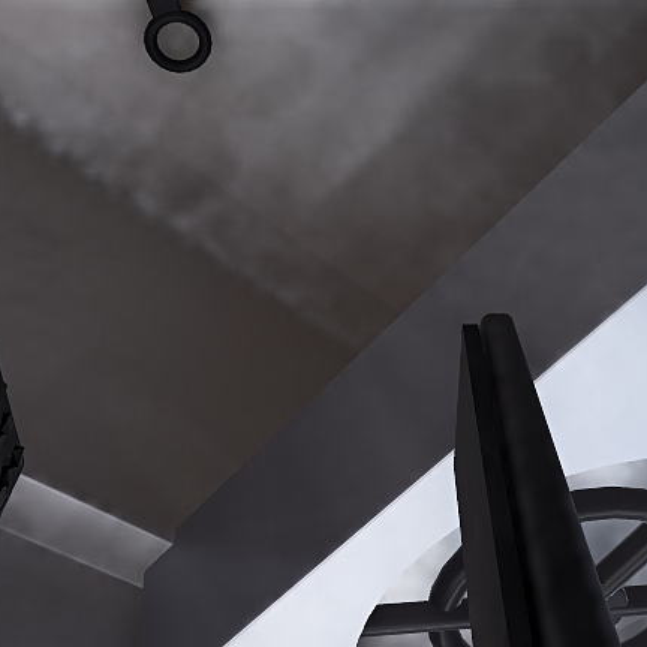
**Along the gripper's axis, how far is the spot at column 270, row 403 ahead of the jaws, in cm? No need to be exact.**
I'd say 15 cm.

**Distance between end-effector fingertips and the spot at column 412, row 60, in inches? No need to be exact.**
approx 9 in

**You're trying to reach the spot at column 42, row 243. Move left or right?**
I'd say left.

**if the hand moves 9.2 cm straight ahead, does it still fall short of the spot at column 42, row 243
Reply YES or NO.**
YES

